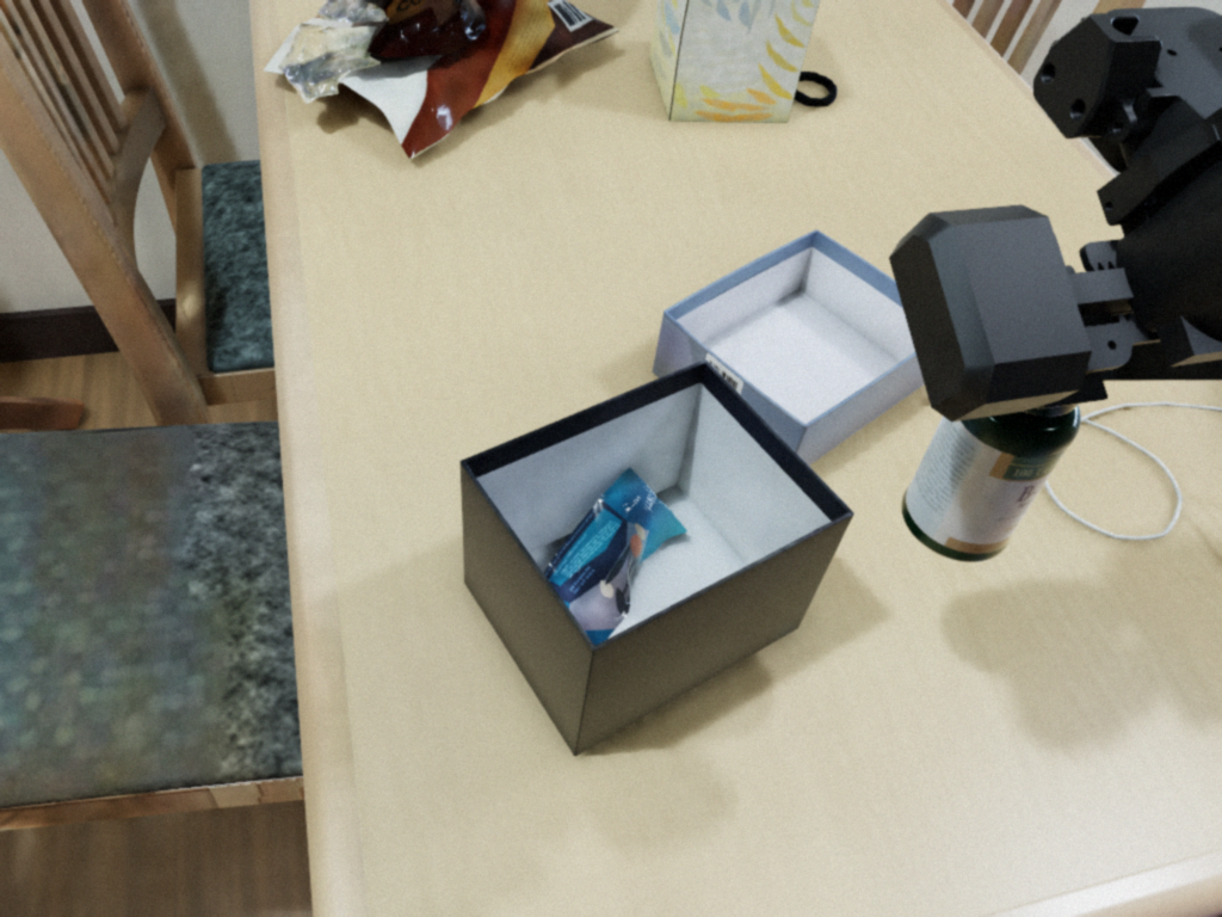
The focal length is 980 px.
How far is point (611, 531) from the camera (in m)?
0.554
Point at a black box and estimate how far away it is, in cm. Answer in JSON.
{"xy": [788, 548], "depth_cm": 45.8}
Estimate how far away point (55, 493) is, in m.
0.908
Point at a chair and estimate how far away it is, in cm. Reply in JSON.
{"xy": [1032, 29], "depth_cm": 122.0}
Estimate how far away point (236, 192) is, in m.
1.234
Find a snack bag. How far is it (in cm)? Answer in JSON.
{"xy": [306, 59], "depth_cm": 78.5}
